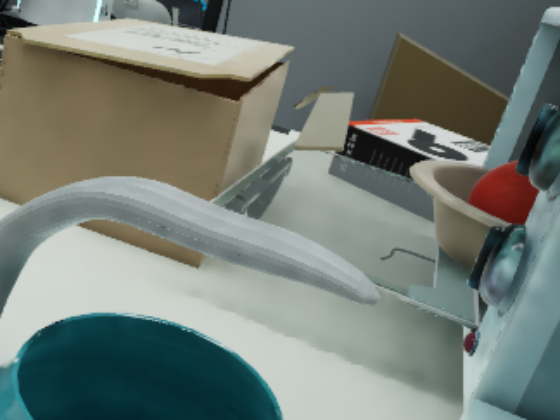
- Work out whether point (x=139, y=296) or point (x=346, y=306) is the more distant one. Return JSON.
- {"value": "point (x=346, y=306)"}
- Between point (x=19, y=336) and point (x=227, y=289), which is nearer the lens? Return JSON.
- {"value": "point (x=19, y=336)"}
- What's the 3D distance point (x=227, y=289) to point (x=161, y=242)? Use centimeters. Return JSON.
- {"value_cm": 5.1}
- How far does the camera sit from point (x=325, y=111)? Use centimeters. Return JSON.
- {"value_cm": 52.2}
